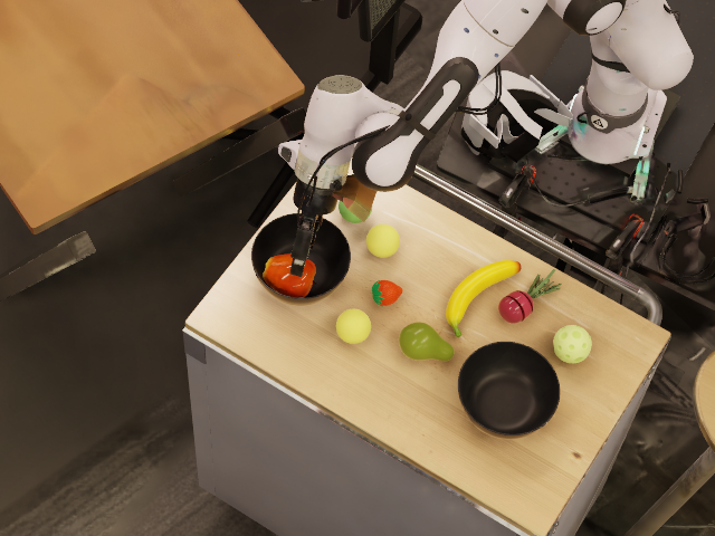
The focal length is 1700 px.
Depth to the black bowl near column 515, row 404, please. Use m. 2.8 m, roughly.
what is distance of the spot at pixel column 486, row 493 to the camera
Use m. I'd estimate 2.8 m.
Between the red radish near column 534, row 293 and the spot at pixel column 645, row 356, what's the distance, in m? Straight line: 0.2 m.
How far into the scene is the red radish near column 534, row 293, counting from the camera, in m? 2.9 m from the camera.
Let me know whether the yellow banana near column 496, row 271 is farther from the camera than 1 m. yep
